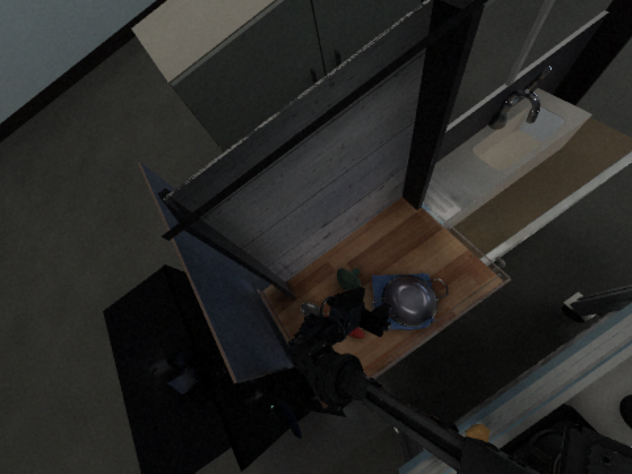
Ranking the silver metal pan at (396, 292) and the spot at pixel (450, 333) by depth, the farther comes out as the spot at pixel (450, 333).
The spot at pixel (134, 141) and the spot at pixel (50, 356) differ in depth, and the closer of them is the spot at pixel (50, 356).
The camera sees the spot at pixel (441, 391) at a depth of 36.9 inches.
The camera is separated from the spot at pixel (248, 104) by 33.4 inches.
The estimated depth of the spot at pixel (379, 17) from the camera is 36.2 inches.
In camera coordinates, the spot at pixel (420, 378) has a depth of 37.7 inches.
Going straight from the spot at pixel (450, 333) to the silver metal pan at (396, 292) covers 23.5 inches.
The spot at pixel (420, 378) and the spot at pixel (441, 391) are 2.6 inches apart.
